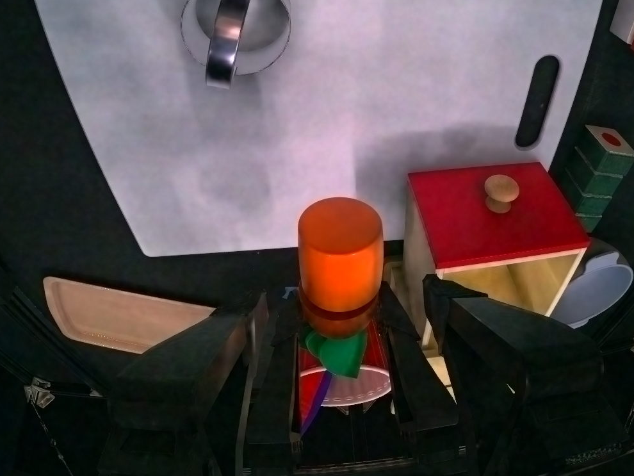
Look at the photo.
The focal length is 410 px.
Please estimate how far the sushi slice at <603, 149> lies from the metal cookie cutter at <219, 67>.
I'd say 27.4 centimeters.
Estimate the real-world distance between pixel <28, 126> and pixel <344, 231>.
About 26.1 centimeters apart.
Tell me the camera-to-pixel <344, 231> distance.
16.3 centimeters, roughly.
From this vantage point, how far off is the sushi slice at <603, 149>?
It's about 25.0 centimeters away.
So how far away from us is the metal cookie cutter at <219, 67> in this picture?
That's 15.8 centimeters.
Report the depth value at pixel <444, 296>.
Its depth is about 12.2 centimeters.
